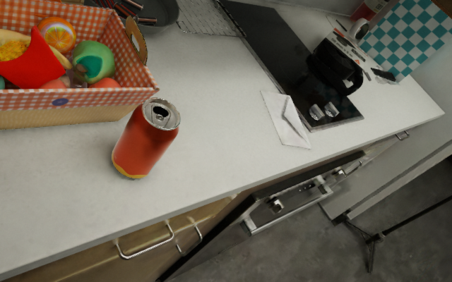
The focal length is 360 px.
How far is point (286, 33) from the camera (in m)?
1.161
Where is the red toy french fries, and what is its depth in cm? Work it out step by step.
Pixel: (41, 64)
Opposite edges: (5, 78), (50, 49)
Apparent span = sqrt((50 - 5)^2 + (78 - 49)^2) = 54 px
True span ≈ 6.8 cm
Distance = focal length * true span / apparent span = 360 * 6.8 / 54 = 45.3 cm
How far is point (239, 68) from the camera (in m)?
0.888
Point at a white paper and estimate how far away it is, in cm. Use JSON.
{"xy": [282, 116], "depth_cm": 85.0}
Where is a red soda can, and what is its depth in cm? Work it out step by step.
Pixel: (138, 154)
Opposite edges: (126, 176), (167, 100)
Apparent span = sqrt((167 - 126)^2 + (176 - 100)^2) = 86 px
True span ≈ 12.6 cm
Distance = focal length * true span / apparent span = 360 * 12.6 / 86 = 52.7 cm
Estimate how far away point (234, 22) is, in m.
1.013
